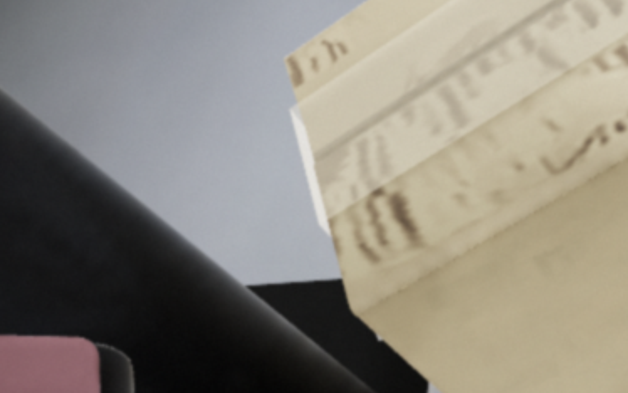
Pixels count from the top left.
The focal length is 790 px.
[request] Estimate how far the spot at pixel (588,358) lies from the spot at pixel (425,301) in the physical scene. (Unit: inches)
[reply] Approx. 2.9in
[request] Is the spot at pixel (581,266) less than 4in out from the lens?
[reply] No
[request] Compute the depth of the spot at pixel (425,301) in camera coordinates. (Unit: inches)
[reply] Approx. 7.8in
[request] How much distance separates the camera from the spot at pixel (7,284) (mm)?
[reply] Approx. 345mm
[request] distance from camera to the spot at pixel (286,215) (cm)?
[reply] Approx. 165.5cm
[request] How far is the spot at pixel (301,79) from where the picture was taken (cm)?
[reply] Approx. 26.0cm
